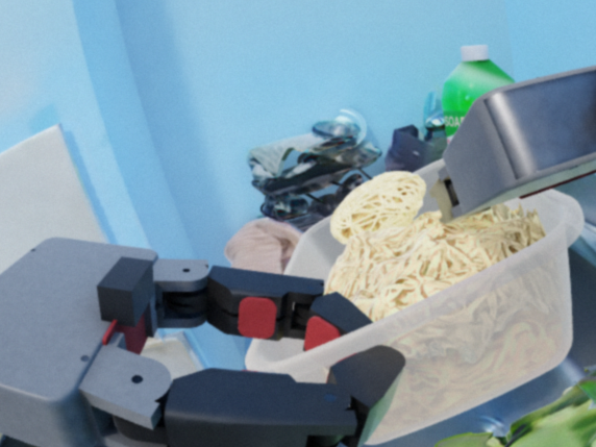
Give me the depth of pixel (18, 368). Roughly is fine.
6 inches

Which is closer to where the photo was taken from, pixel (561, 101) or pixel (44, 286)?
pixel (561, 101)

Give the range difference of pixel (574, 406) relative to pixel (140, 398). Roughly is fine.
1 inch

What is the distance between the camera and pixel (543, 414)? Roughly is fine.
7 inches

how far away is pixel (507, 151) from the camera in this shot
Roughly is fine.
6 inches

